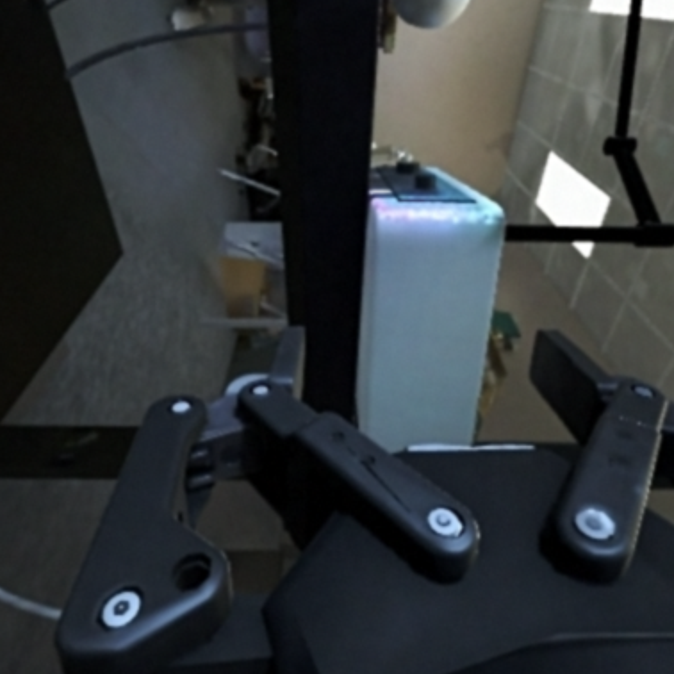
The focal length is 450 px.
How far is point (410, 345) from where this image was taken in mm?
161

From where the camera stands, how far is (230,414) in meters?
0.118

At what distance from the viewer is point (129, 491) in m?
0.088

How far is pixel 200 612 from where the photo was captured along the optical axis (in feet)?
0.232

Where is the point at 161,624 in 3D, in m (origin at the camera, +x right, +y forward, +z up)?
(-0.024, 0.068, -0.039)

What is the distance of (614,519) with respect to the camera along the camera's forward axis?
0.079m

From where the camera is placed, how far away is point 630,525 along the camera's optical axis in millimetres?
78

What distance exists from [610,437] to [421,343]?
2.83 inches

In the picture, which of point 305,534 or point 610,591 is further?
point 305,534

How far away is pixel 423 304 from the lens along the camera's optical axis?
6.05 inches

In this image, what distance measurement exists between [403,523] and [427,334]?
90 millimetres

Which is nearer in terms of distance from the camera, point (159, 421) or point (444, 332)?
point (159, 421)

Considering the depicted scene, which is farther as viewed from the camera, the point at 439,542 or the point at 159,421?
the point at 159,421

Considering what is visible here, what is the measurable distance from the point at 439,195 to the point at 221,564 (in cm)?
13.0

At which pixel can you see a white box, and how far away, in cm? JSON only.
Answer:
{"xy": [452, 305], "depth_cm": 15.4}

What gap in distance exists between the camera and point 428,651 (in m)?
0.068

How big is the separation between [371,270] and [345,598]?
9.9cm

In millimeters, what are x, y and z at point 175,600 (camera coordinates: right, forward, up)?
(-23, 70, -37)
